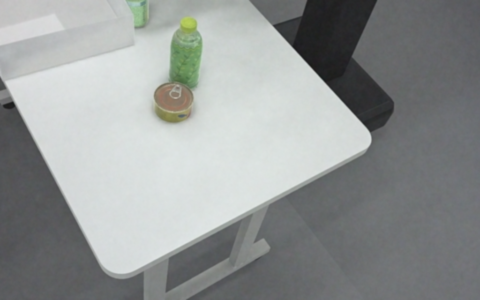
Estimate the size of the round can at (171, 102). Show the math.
True size ≈ 7.3 cm
Opposite edges: (153, 102), (193, 102)
Size in pixels = 193 - 153 = 40 px
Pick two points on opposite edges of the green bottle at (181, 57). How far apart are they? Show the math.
True size ≈ 6.0 cm
Opposite edges: (169, 56), (201, 60)
Size in pixels = √((201 - 169)² + (60 - 56)²) = 32 px
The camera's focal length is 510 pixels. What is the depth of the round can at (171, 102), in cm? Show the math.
Distance from the camera = focal length · true size / size in pixels = 510 · 7.3 / 40 = 93.1 cm
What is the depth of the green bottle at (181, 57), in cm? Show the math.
Distance from the camera = focal length · true size / size in pixels = 510 · 6.0 / 32 = 95.6 cm
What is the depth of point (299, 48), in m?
1.808
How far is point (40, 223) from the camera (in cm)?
162.5
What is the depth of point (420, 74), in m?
2.349
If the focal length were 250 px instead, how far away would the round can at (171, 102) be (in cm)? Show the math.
Distance from the camera = focal length · true size / size in pixels = 250 · 7.3 / 40 = 45.6 cm
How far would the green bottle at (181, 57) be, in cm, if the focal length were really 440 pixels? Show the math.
Distance from the camera = focal length · true size / size in pixels = 440 · 6.0 / 32 = 82.5 cm
